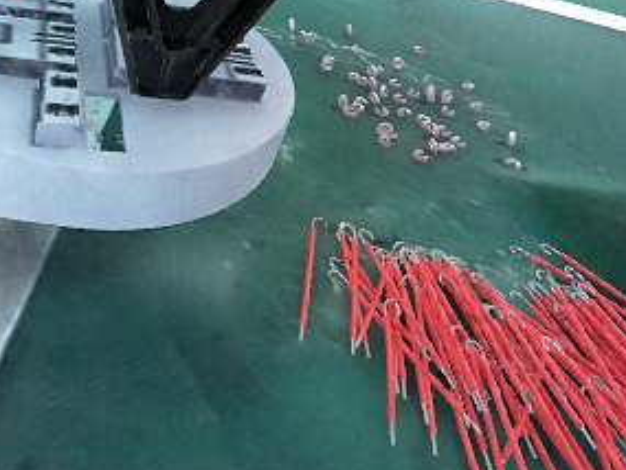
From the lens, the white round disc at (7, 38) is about 113 mm away.
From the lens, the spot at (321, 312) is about 159 mm away.
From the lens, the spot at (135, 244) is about 150 mm away.
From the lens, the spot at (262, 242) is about 170 mm away.
